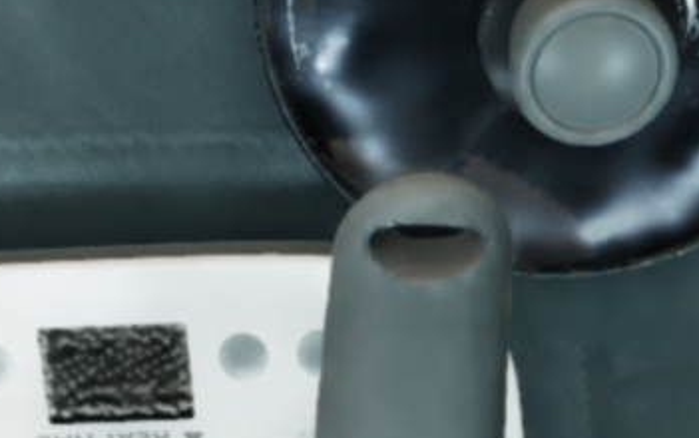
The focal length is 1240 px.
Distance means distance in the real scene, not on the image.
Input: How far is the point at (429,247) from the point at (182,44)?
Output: 10.6 cm
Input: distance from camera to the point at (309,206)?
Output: 24.3 cm
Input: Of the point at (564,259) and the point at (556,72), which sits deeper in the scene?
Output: the point at (564,259)
